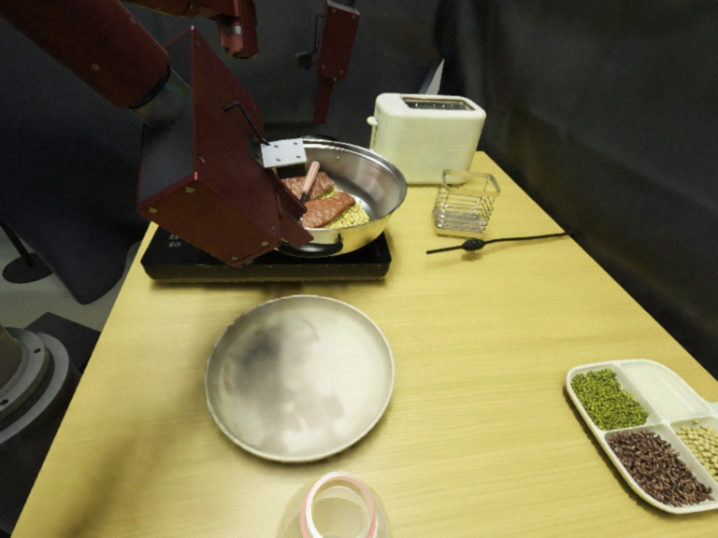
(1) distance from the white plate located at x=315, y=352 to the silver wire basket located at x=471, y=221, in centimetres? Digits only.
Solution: 43.0
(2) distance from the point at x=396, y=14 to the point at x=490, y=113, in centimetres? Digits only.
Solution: 39.2
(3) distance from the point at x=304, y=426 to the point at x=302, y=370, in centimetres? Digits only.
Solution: 6.8
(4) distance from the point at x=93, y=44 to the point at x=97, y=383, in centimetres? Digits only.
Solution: 36.1
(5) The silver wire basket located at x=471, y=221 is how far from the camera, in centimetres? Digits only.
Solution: 70.5
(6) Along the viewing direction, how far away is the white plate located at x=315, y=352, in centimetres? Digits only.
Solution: 44.6
